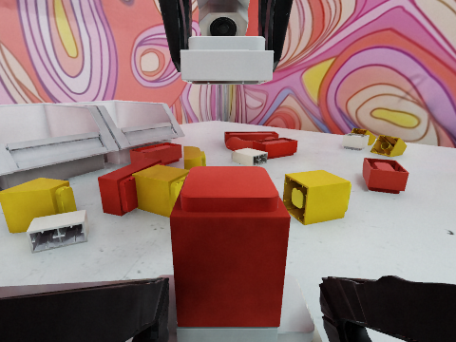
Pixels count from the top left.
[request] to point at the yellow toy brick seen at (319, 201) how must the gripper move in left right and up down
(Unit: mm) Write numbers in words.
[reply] Right by sixty-seven millimetres, up by twenty millimetres
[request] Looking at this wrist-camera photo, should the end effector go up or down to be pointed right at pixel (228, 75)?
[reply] Up
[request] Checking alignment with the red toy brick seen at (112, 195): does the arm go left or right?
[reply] Left
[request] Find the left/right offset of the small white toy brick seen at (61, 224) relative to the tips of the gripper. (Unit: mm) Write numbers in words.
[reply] Left by one hundred ten millimetres
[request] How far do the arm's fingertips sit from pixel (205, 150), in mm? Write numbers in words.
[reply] Three hundred fifty-three millimetres
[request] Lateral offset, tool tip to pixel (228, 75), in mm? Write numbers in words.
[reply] Left by four millimetres
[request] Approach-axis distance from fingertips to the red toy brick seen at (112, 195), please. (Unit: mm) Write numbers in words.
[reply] One hundred twenty millimetres
